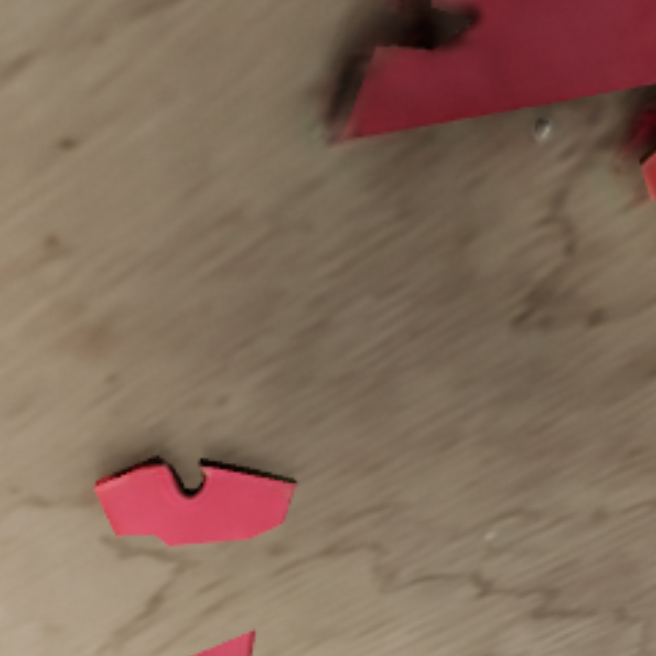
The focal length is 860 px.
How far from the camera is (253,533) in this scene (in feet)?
0.495

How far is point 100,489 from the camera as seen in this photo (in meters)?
0.144

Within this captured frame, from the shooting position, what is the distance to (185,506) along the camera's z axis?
147mm

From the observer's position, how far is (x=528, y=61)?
4.18 inches

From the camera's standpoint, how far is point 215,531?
0.493 feet

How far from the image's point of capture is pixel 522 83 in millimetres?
107
